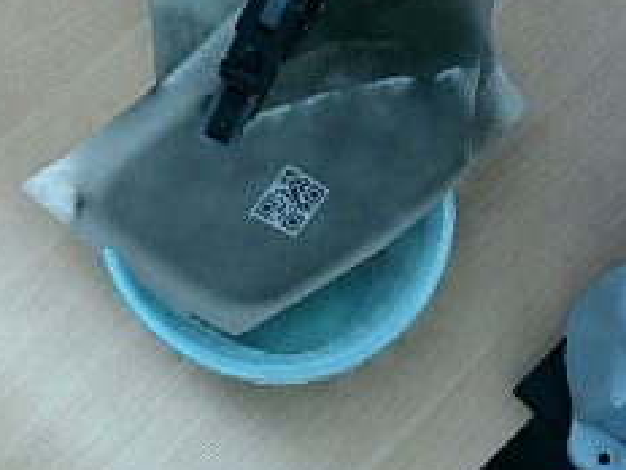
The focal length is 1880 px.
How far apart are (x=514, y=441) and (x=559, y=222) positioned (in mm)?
187

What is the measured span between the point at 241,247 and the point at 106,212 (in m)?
0.086

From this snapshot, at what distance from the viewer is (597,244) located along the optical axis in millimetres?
1269

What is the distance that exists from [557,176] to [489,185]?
1.84 inches

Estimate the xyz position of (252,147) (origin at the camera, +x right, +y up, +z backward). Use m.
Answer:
(-0.037, 0.054, -1.151)

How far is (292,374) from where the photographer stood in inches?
45.10

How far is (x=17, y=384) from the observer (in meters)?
1.217

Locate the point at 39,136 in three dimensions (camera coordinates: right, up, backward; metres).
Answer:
(-0.185, 0.067, -1.270)

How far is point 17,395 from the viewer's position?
121.5cm

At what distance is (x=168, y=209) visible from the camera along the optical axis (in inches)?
45.34

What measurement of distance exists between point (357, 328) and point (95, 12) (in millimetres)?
296

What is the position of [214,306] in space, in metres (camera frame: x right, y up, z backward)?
(-0.061, -0.044, -1.171)

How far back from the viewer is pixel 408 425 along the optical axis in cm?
122.4

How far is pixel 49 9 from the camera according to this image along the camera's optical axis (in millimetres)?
1300

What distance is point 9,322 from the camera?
122.9cm

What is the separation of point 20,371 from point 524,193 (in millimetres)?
358

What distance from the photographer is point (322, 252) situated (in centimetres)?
117.0
